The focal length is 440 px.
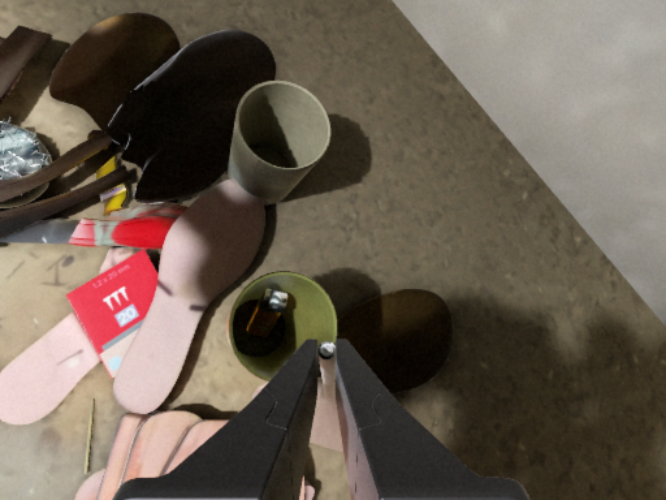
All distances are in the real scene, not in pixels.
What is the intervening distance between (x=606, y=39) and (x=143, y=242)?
1.648 ft

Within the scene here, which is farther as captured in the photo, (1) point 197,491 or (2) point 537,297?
(2) point 537,297

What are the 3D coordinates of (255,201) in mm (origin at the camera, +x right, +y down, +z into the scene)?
(-71, -45, 401)

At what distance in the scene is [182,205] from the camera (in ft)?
1.291

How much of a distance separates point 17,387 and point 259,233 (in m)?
0.224

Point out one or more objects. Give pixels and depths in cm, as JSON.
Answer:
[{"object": "pink insoles", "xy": [190, 284], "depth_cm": 37.6}, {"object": "black rounded sheet", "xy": [200, 76], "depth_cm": 39.8}]

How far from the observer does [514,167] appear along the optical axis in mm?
544

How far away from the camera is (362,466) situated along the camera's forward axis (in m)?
0.095

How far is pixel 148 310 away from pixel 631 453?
57.1cm

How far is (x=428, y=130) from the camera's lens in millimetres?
512

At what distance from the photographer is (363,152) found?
1.570 ft

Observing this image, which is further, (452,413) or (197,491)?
(452,413)

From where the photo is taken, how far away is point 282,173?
33.3 cm

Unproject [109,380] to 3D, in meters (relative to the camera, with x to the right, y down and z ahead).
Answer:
(-0.185, 0.109, 0.362)

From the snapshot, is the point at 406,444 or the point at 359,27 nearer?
the point at 406,444

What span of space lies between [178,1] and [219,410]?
0.401 m

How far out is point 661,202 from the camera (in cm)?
53.4

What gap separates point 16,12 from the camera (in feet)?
1.278
